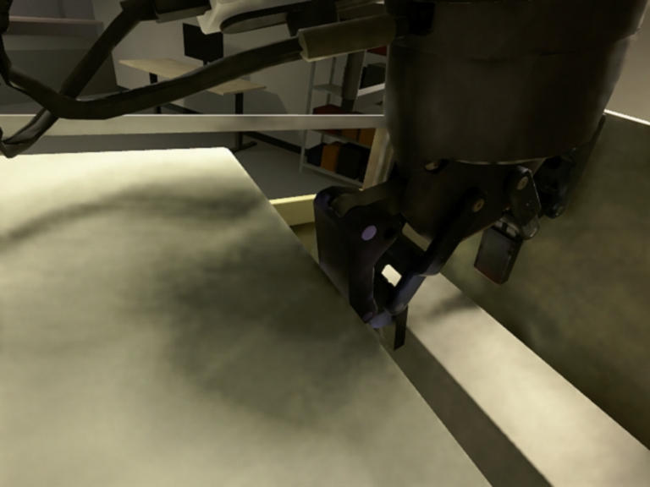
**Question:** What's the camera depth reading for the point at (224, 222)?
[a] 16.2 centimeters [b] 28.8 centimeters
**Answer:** [a]

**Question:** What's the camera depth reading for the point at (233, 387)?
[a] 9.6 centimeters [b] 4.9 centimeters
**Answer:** [a]

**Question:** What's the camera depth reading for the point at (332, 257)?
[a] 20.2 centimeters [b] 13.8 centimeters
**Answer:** [b]

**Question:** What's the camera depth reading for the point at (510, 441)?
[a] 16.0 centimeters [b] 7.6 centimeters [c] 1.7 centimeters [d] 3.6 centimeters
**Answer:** [a]

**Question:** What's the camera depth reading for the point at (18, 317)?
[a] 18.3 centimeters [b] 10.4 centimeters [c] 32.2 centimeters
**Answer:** [b]

